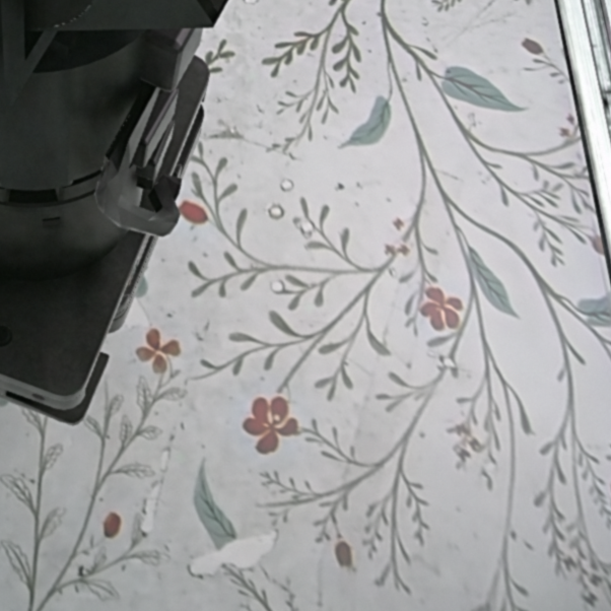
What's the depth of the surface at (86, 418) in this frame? Roughly 445 millimetres
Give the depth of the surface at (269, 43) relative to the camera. Roughly 508 millimetres
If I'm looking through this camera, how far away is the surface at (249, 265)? Roughly 475 millimetres
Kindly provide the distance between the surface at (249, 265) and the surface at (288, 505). Roughly 88 millimetres
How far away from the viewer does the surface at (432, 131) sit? Roughly 508 millimetres
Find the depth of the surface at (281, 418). Roughly 458 millimetres
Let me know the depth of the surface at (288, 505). Roughly 448 millimetres
